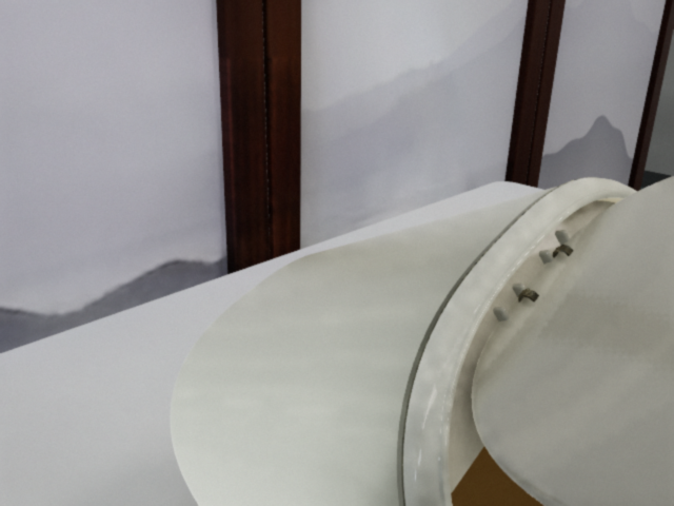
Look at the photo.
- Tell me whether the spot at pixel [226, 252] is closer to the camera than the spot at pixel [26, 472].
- no
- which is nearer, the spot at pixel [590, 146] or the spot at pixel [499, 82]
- the spot at pixel [499, 82]
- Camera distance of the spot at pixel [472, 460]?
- 13.0 cm
